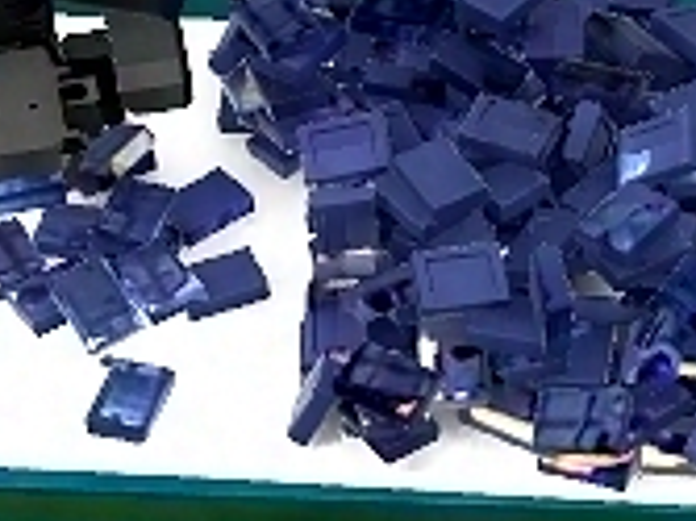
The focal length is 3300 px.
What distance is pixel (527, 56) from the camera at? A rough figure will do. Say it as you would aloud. one hundred eighty-three centimetres
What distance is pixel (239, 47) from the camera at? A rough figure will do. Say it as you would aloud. one hundred eighty-four centimetres
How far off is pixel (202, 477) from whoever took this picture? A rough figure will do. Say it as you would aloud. one hundred seventy centimetres
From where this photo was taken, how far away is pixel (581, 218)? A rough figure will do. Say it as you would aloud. one hundred seventy-five centimetres
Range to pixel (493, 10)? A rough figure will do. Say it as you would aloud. one hundred eighty-two centimetres
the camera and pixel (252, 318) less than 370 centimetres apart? yes
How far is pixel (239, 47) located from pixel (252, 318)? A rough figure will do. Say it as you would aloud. sixteen centimetres
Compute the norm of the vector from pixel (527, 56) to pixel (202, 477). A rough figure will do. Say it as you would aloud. thirty-one centimetres
